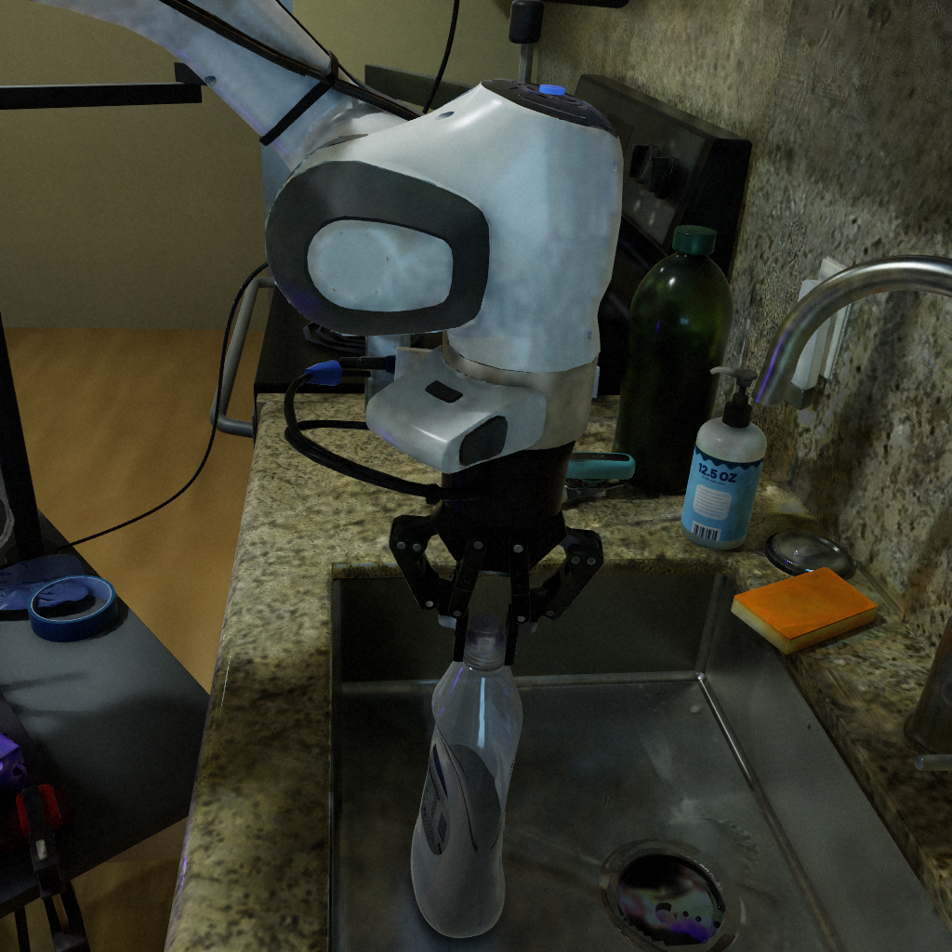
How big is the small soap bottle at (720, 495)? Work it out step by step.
Physical size ~ 12.7 cm
Edge pixels: (710, 548), (734, 427)
Size in pixels = sqrt((734 - 710)**2 + (548 - 427)**2) = 123 px
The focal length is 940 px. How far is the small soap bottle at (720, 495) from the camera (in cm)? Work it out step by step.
Depth = focal length * physical size / size in pixels = 940 * 12.7 / 123 = 97.1 cm
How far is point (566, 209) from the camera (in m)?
0.446
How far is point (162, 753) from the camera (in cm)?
82.2
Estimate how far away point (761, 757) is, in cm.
86.6
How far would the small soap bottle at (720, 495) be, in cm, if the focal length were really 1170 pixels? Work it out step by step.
Depth = focal length * physical size / size in pixels = 1170 * 12.7 / 123 = 120.8 cm
